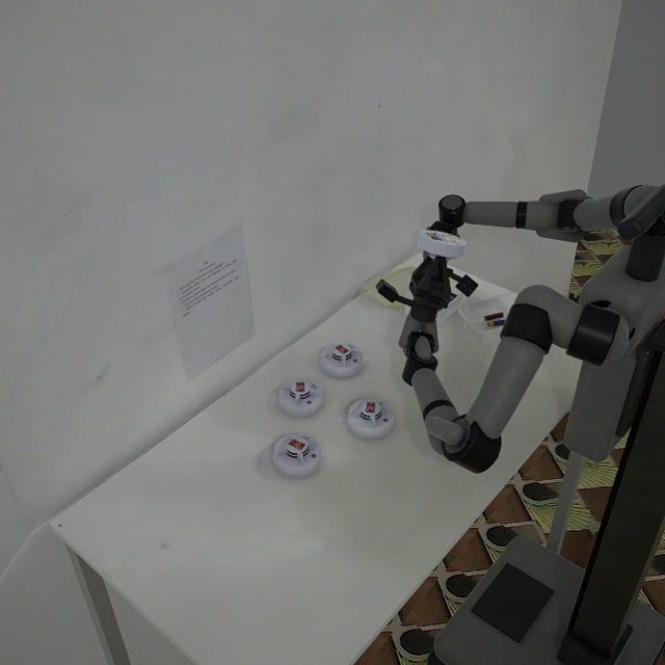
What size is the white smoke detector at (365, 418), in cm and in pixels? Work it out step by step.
True span ≈ 9.2 cm
Endpoints: (348, 418), (392, 418)
Span in the image = 392 - 348 = 44 px
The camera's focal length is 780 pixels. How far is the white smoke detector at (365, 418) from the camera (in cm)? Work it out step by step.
Distance from the camera = focal length × true span / span in the image = 780 × 9.2 / 44 = 163.1 cm
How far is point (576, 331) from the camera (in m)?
1.301
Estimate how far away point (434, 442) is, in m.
1.390
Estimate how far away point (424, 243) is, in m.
1.554
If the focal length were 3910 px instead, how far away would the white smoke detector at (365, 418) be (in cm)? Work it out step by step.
Distance from the camera = focal length × true span / span in the image = 3910 × 9.2 / 44 = 817.5 cm
